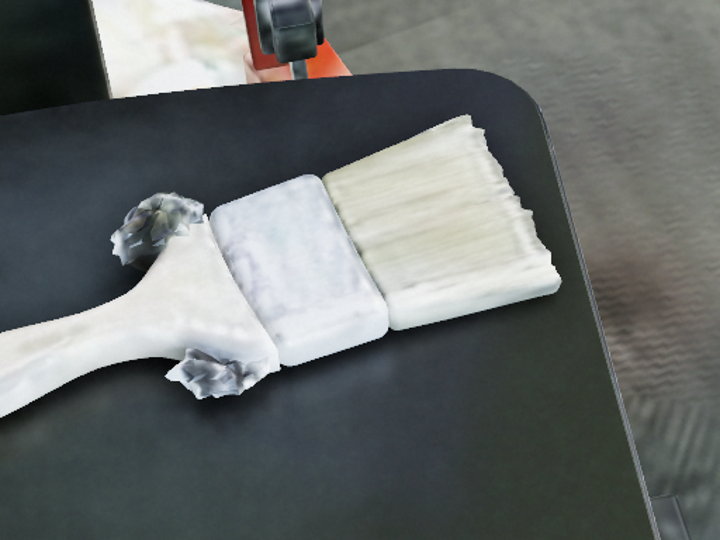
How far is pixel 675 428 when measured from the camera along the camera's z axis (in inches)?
52.82

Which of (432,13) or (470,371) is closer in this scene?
(470,371)

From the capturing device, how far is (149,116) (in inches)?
23.83

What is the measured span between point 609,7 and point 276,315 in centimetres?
106.6

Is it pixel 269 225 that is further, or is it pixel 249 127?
pixel 249 127

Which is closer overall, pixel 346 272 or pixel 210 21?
pixel 346 272

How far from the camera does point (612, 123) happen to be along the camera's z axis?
1.50 meters

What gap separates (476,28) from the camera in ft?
5.12

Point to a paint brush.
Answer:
[470,238]

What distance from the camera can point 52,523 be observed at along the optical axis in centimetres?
52.5

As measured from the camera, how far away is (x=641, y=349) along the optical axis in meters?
1.38

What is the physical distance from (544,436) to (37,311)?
14.1 centimetres

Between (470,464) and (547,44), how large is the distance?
3.434 feet

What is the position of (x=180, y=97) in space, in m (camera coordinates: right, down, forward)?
(-0.052, -0.050, 0.609)

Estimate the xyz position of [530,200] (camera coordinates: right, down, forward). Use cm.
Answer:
(4.7, -1.9, 57.9)

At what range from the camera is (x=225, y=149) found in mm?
596

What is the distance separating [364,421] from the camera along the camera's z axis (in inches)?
21.20

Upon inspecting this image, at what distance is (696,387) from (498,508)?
859mm
